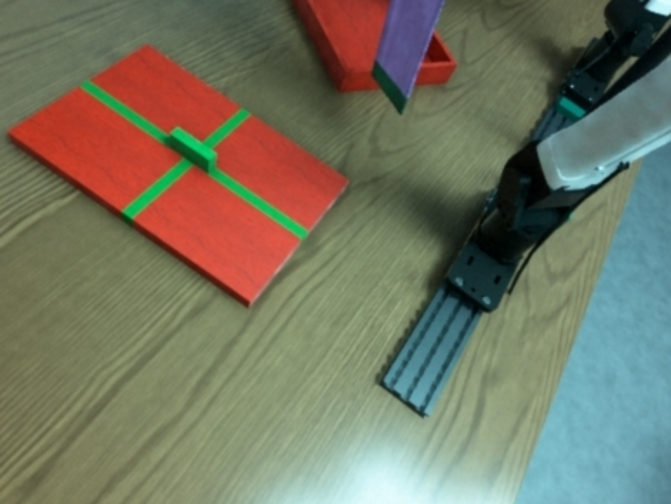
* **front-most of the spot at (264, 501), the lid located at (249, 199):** The spot at (264, 501).
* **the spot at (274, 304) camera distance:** 54.2 centimeters.
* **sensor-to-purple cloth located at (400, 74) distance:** 61.1 centimeters.
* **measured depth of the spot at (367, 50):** 79.8 centimeters.
